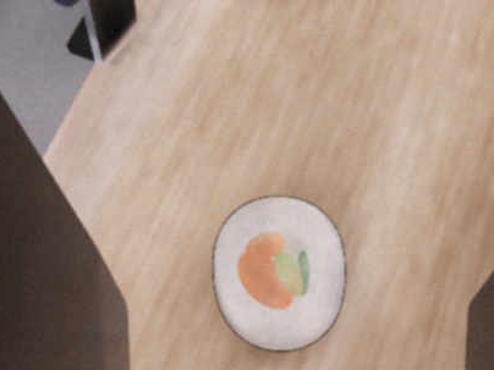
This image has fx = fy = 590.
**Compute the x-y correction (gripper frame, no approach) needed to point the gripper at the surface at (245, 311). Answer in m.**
0.010 to the left and 0.013 down

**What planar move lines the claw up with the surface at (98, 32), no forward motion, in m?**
0.058 to the left and 0.057 up

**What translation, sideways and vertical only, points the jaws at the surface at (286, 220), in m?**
0.000 to the left and 0.008 up

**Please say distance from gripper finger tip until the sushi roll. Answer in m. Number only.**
0.046

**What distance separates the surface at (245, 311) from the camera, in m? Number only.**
0.138

